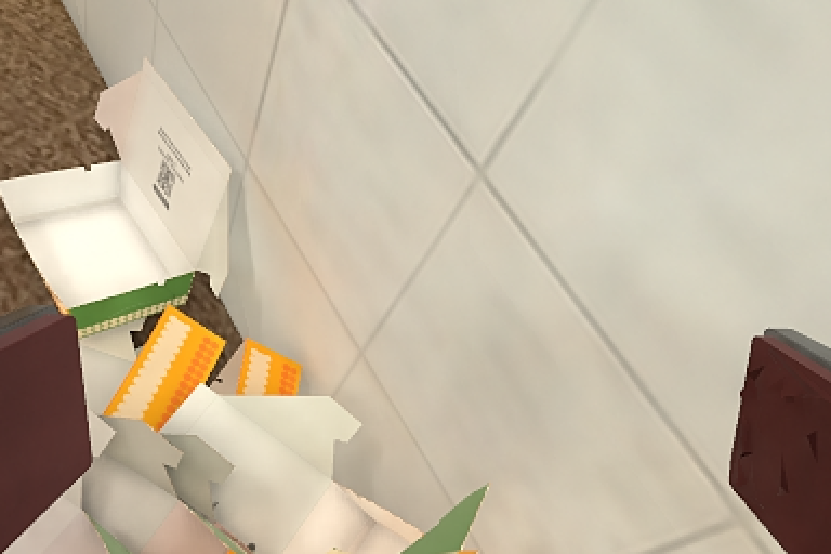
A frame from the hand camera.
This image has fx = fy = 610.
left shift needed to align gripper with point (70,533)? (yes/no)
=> Yes
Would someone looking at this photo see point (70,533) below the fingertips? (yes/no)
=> Yes
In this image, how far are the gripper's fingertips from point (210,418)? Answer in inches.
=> 15.5 inches
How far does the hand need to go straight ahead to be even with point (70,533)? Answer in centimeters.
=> 25.2 centimeters
